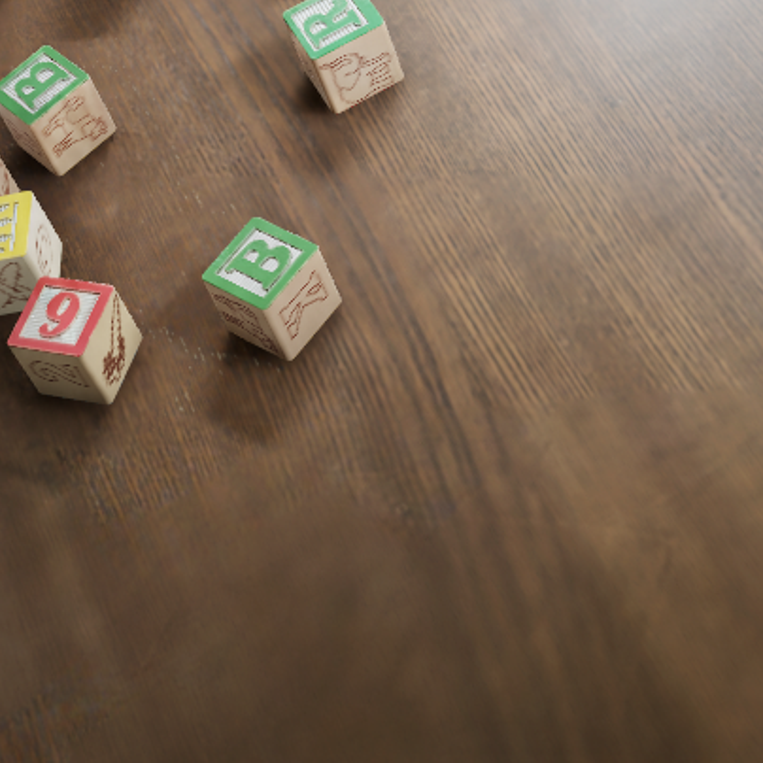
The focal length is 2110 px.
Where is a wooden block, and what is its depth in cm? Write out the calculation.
Pixel: (74, 335)
Edges: (22, 312), (129, 366)
Apparent size = √((129 - 22)² + (366 - 312)²) = 120 px
Real size ≈ 4.2 cm
Distance from the camera = focal length · real size / apparent size = 2110 · 4.2 / 120 = 73.8 cm
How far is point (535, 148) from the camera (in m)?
0.740
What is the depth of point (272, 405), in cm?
70.4
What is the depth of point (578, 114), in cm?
74.4
